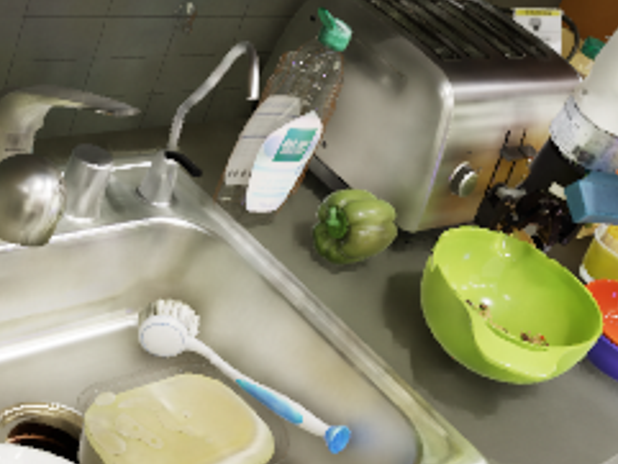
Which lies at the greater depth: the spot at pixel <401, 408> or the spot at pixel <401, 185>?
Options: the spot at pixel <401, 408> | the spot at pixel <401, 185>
the spot at pixel <401, 185>
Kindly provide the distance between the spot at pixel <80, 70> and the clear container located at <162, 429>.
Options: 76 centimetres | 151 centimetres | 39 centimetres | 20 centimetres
39 centimetres
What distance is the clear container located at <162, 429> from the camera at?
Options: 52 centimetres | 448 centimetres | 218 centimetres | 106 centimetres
106 centimetres
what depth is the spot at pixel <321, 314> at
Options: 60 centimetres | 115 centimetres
115 centimetres
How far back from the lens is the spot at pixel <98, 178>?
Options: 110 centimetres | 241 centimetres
110 centimetres
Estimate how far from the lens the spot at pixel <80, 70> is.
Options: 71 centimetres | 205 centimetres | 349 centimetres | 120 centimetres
120 centimetres
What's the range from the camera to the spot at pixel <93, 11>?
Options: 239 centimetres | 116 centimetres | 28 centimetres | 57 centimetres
116 centimetres
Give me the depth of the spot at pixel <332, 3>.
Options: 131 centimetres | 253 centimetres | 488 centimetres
131 centimetres
